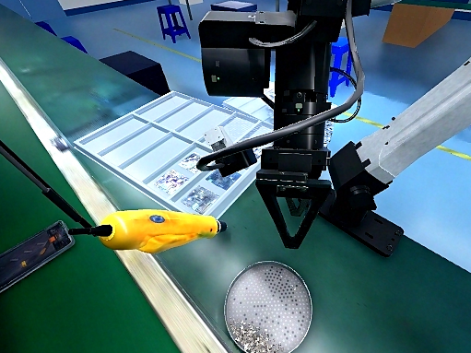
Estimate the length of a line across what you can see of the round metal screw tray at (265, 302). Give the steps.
True size ≈ 13.2 cm
Opposite edges: (224, 310), (312, 310)
Apparent size = 312 - 224 = 88 px
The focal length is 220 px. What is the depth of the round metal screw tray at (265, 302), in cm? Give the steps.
Distance from the camera = focal length × true size / apparent size = 220 × 13.2 / 88 = 33.0 cm
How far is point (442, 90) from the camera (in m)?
0.249
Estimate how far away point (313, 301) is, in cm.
34.1
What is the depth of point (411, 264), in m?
0.375
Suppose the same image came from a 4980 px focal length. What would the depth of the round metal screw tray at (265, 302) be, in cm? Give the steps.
Distance from the camera = focal length × true size / apparent size = 4980 × 13.2 / 88 = 747.0 cm
